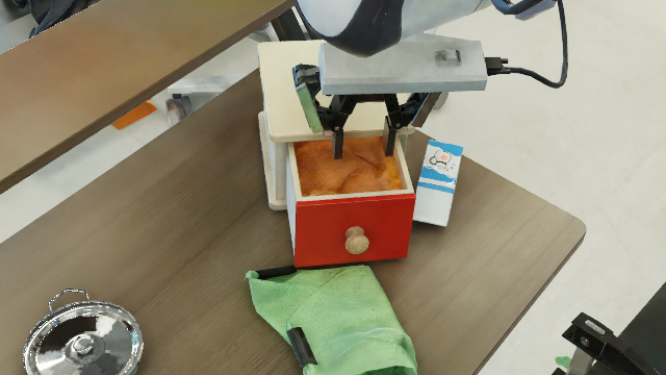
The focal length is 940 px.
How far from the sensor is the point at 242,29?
1.018m

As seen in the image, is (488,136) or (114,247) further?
(488,136)

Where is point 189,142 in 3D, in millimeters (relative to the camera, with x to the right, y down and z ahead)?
(-161, -51, 1072)

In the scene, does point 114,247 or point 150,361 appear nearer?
point 150,361

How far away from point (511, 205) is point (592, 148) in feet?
3.925

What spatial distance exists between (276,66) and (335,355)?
1.057ft

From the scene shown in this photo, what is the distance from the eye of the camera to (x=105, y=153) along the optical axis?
2044 millimetres

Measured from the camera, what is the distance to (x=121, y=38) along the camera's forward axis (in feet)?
3.258

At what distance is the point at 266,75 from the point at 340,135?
5.58 inches

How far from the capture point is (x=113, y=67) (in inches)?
37.74

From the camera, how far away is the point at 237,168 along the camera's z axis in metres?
1.046

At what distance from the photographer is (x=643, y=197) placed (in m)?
2.045

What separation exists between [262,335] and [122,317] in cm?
12.9

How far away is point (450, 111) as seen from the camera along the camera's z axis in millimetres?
2204

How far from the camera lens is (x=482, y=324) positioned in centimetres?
91.2

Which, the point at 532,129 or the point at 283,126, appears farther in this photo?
the point at 532,129

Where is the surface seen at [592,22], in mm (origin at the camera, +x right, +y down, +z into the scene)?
(701, -446, 2492)
